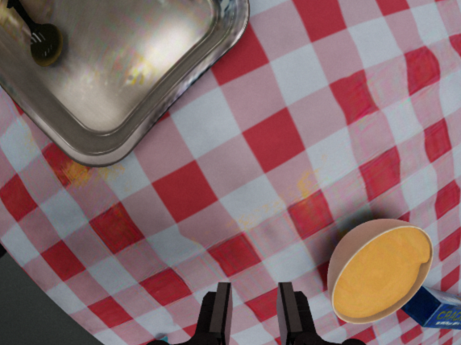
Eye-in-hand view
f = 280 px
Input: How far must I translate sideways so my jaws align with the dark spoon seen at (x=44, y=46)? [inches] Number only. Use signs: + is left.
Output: 6.9
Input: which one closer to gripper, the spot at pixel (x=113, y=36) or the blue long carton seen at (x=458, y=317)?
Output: spot at pixel (x=113, y=36)
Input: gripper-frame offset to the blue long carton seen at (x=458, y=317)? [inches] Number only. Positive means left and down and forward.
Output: [-13.1, 8.0, 4.9]
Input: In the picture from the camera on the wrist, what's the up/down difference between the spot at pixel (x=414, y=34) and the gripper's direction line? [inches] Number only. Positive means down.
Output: -6.9
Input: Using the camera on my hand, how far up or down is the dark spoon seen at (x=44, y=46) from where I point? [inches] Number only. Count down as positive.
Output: -6.3
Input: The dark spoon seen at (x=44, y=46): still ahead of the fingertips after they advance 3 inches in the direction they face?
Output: Yes.
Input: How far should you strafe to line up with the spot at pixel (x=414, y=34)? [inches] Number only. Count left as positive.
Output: -6.4
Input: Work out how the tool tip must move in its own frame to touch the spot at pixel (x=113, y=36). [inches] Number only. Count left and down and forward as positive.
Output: [4.5, -6.2, 4.2]
